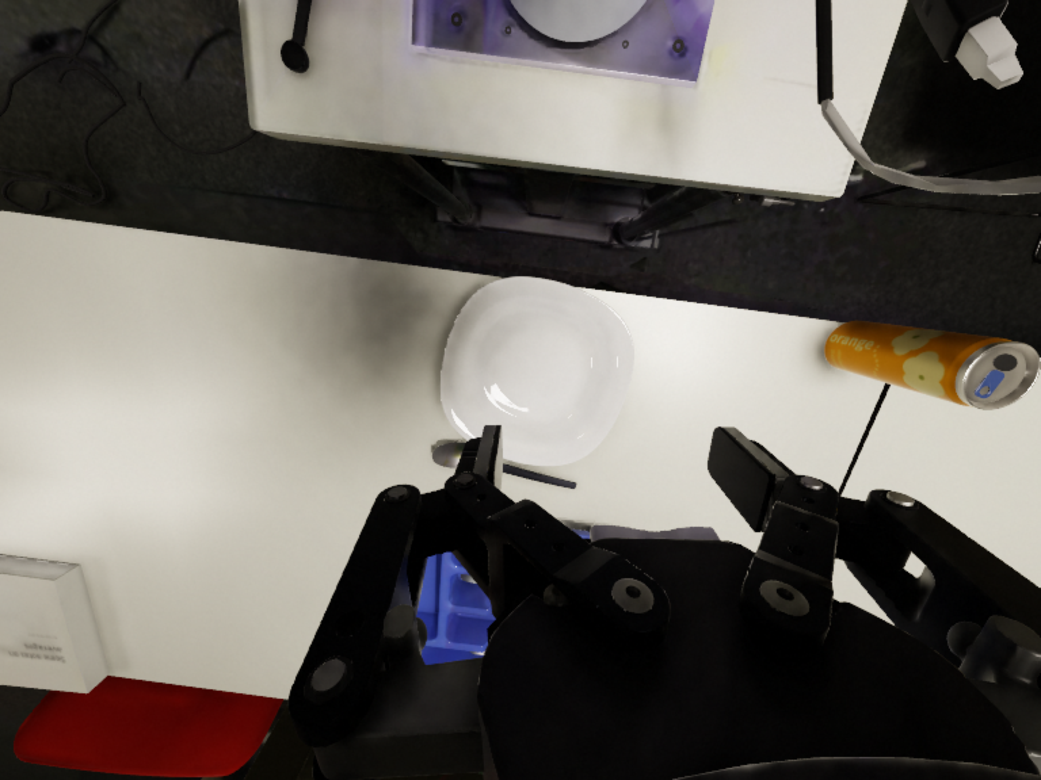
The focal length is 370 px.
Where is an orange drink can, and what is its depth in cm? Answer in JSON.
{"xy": [975, 379], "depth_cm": 29.3}
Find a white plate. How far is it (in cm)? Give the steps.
Position in the image: (517, 337)
Edge pixels: (447, 342), (624, 401)
Apparent span = √((624 − 447)² + (401 − 342)²) = 187 px
Actual span ≈ 21.0 cm
Depth = focal length × actual span ÷ apparent span = 370 × 21.0 ÷ 187 = 41.6 cm
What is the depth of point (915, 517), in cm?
9.2
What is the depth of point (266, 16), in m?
0.34
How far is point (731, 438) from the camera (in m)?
0.13
